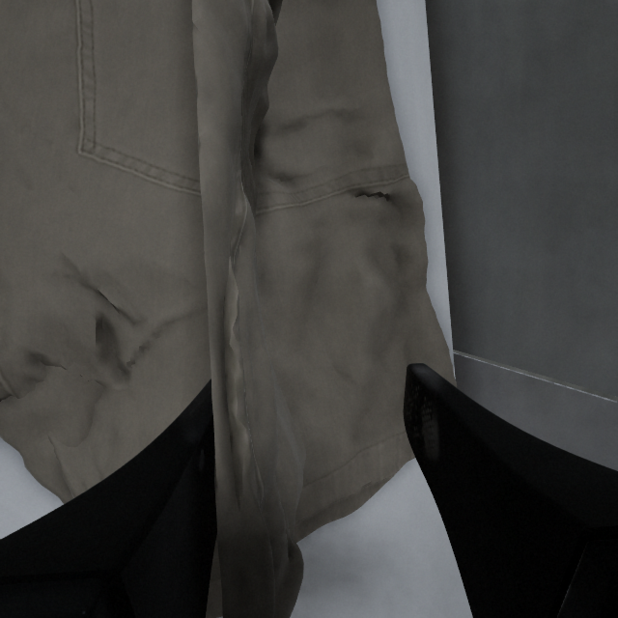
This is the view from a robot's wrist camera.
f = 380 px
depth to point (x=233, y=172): 9.2 cm
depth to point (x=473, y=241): 25.8 cm
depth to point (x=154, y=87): 17.4 cm
